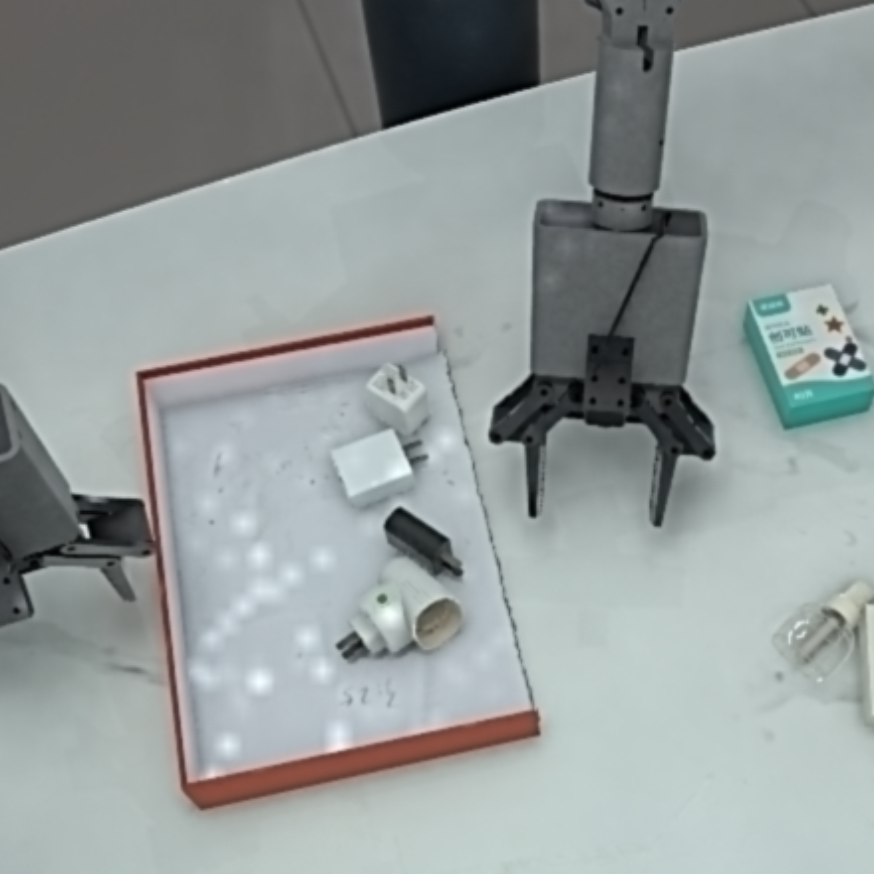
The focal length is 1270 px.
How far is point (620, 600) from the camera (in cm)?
87.4
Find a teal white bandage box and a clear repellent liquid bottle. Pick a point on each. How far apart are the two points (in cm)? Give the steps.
Teal white bandage box: at (819, 334), depth ≈ 93.8 cm
Clear repellent liquid bottle: at (811, 626), depth ≈ 83.7 cm
Difference across the image ≈ 21.0 cm
Depth difference = 93.8 - 83.7 = 10.1 cm
Straight-line distance = sqrt(difference across the image^2 + depth difference^2) = sqrt(21.0^2 + 10.1^2) = 23.3 cm
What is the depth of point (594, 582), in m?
0.880
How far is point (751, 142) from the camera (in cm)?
106.3
